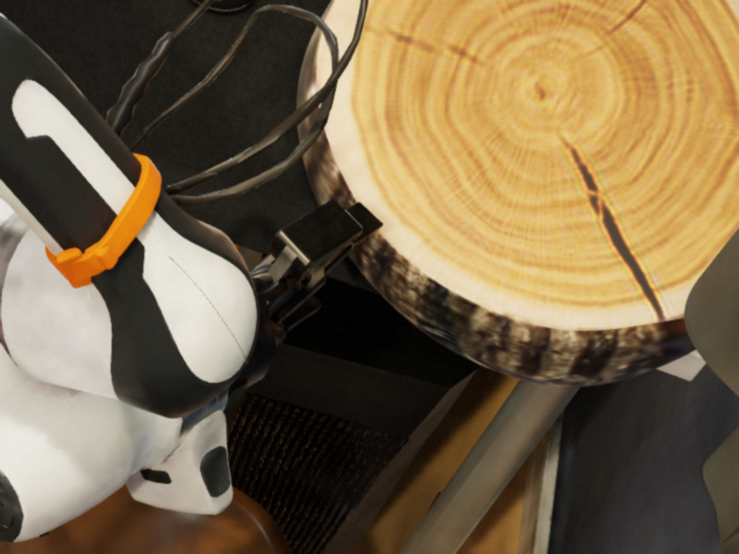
If I drew a straight line from the surface at (726, 341) to the surface at (244, 250), how long would it be? Use m. Roughly is fine. Use a full sentence.
Answer:
The 3D distance between the surface at (726, 341) and the surface at (244, 250) comes to 0.7 m.
From the camera's point of view, is the surface at (432, 108) more than 0.7 m away?
Answer:
yes
Which is nearer to us in this shot, the surface at (730, 283) or the surface at (244, 250)? Use a full sentence.
Answer:
In the comparison between the surface at (730, 283) and the surface at (244, 250), the closer to the camera is the surface at (730, 283).
distance camera the surface at (510, 218)
Use m. Roughly is fine. Use a full sentence.
Answer:
The surface at (510, 218) lies at roughly 1.6 m from the camera.
Give me the range from the camera to the surface at (234, 395). Use m. Roughly is fine. Use a full sentence.
Answer:
The camera sees the surface at (234, 395) at a depth of 1.5 m.
Depth to the surface at (446, 500), please. Use m. Roughly is fine. Use a full sentence.
Answer:
The photo places the surface at (446, 500) at a depth of 2.1 m.
